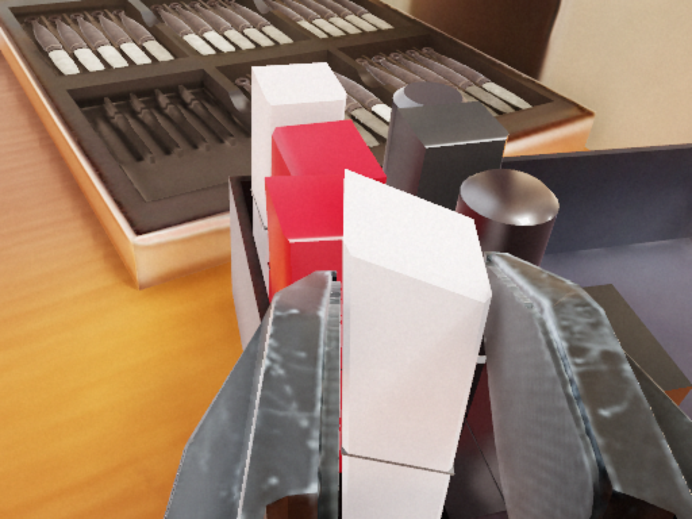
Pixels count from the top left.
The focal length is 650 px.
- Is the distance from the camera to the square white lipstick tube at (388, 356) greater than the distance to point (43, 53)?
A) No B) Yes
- A
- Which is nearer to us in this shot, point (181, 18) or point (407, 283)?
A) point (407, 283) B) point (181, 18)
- A
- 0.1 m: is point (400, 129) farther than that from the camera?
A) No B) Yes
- B
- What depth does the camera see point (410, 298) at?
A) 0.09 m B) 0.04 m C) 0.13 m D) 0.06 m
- A
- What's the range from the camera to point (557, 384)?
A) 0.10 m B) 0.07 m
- B
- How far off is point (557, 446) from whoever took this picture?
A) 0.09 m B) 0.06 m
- B
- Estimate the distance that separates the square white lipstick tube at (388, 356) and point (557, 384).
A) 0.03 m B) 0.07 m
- A
